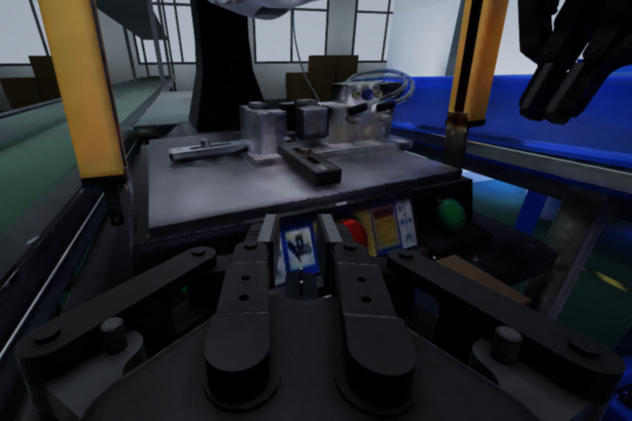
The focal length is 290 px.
Reaching the yellow light curtain at [74, 36] means the fingers travel 15.8 cm left, 11.0 cm up and 9.2 cm forward.
Measured against the claw, the metal fixture block at [257, 124] lies left.
Relative to my fingers, the dark metal bar at [331, 175] is on my right.
